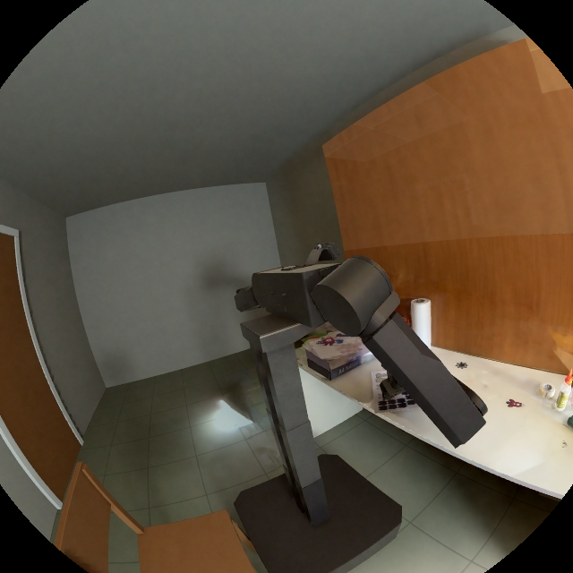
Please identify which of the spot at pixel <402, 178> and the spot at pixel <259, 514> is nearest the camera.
the spot at pixel <259, 514>
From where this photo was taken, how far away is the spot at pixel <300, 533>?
roughly 610mm
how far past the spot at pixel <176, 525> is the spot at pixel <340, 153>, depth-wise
roughly 830mm
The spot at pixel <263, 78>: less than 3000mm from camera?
yes
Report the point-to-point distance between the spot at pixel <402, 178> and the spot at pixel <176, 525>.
roughly 1835mm
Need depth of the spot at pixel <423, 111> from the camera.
roughly 773mm
